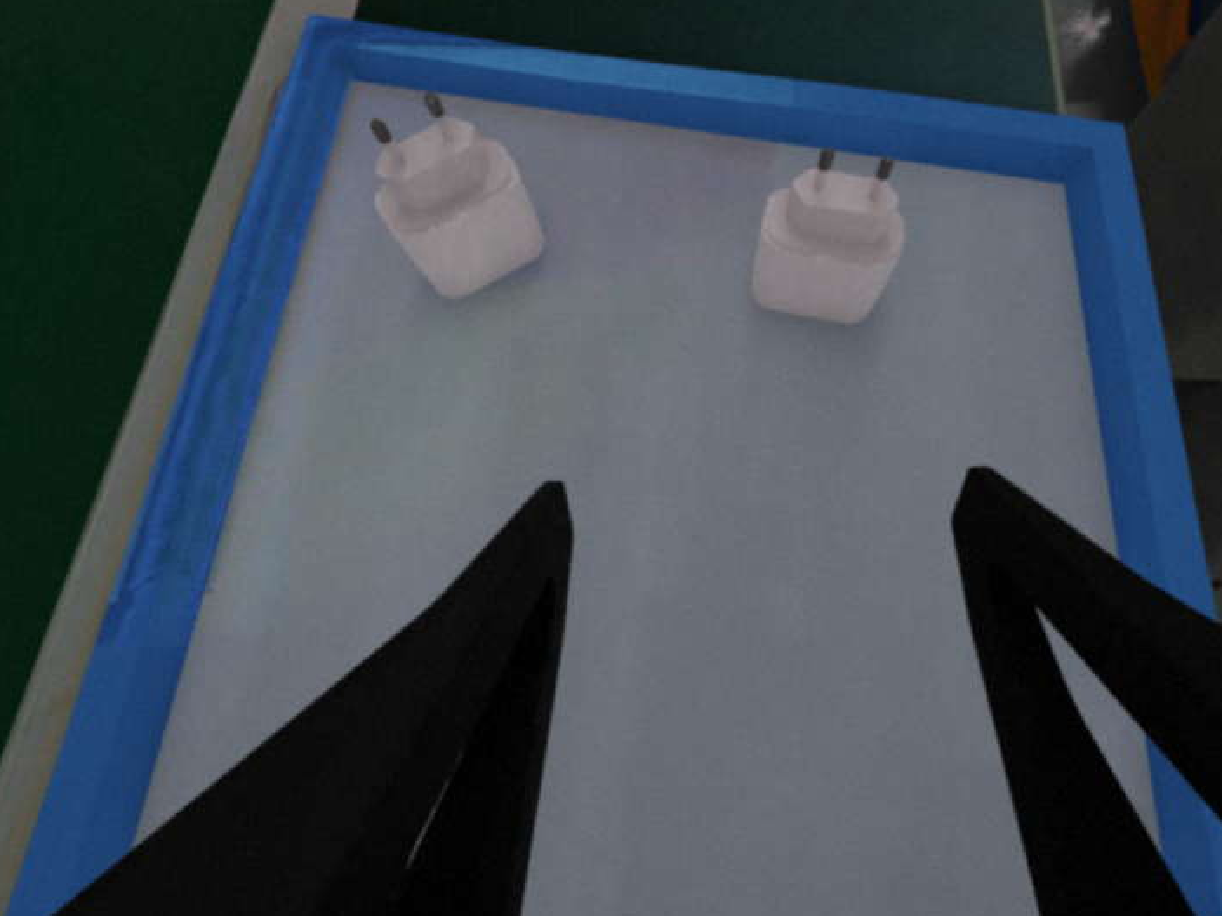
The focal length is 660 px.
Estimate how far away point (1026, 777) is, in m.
0.090
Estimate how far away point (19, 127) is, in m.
0.310
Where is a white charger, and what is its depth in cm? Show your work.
Pixel: (510, 232)
Edge pixels: (415, 262), (530, 203)
Apparent span = √((530 - 415)² + (262 - 203)²) = 129 px
True span ≈ 4.7 cm
Distance from the camera = focal length × true span / apparent span = 660 × 4.7 / 129 = 24.0 cm
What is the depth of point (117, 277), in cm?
28.4
